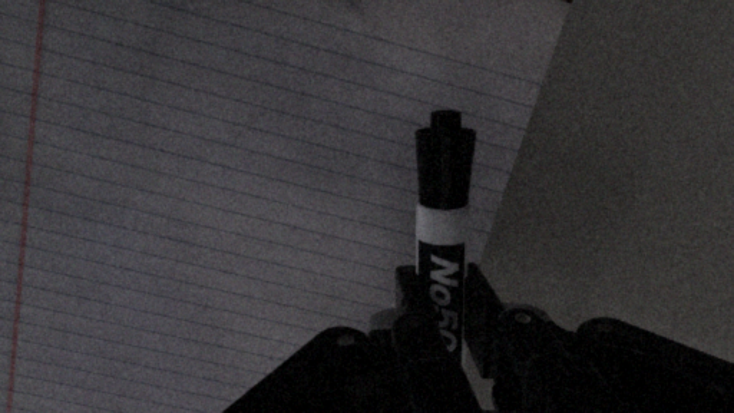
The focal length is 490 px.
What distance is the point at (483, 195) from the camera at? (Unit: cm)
around 19.6 centimetres
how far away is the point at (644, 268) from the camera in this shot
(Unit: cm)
around 30.7 centimetres
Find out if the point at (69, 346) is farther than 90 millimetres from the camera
yes
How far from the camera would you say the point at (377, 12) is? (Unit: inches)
around 7.0 inches
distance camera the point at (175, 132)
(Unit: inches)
around 7.4 inches
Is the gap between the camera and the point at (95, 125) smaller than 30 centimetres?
yes
